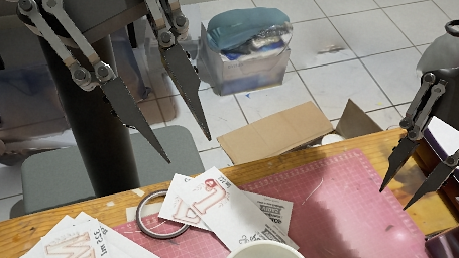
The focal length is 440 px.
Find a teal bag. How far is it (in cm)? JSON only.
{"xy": [235, 24], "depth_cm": 179.4}
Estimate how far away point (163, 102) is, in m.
1.961
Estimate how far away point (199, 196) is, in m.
0.739
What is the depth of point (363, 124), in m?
1.406
